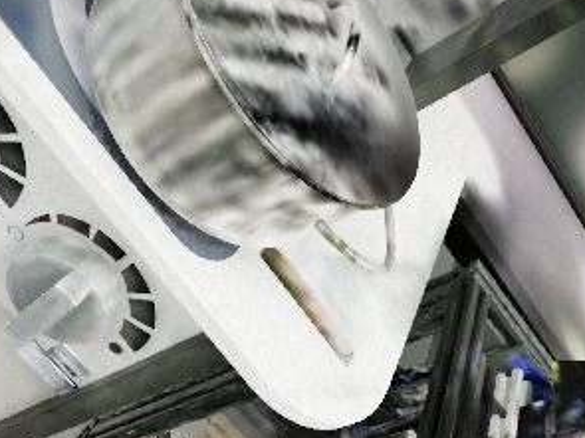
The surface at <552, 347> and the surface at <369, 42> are 0.421 metres apart.
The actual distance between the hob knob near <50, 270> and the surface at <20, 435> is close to 0.112 metres.
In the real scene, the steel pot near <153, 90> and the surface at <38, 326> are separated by 0.101 metres, point to point.
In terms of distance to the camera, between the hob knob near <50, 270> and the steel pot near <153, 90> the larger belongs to the hob knob.
